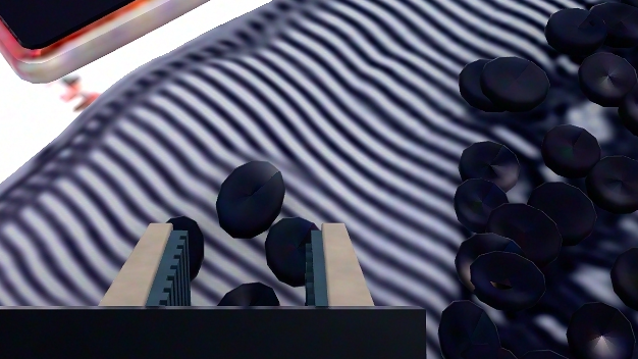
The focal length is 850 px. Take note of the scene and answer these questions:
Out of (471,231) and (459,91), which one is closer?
(471,231)

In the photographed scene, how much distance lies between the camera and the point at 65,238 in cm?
17.7

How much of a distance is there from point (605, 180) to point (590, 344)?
0.041 metres

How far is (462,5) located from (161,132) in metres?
0.092

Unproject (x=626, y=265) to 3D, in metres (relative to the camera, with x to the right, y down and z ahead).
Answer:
(0.063, 0.018, 0.175)

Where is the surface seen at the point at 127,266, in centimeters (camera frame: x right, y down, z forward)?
(-3.1, 1.4, 13.8)

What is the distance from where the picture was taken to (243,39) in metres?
0.222

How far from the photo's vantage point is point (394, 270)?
0.598 ft

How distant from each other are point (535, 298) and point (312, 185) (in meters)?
0.056

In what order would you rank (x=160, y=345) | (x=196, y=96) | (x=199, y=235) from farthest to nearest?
(x=196, y=96) > (x=199, y=235) > (x=160, y=345)

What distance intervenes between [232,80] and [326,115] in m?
0.024

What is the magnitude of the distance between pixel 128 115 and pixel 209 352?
0.169 m

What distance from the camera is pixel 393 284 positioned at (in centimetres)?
18.0

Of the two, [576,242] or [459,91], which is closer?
[576,242]

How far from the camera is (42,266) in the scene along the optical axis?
6.80 inches

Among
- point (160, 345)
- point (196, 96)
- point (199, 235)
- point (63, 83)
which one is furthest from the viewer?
point (63, 83)

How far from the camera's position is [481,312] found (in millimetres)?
167

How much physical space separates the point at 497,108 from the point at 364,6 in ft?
0.164

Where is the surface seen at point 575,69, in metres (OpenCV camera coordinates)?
(0.062, -0.027, 0.209)

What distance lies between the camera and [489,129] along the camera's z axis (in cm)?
20.3

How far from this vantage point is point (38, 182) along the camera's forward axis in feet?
0.621

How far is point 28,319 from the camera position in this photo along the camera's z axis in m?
0.033

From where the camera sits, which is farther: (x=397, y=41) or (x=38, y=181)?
(x=397, y=41)
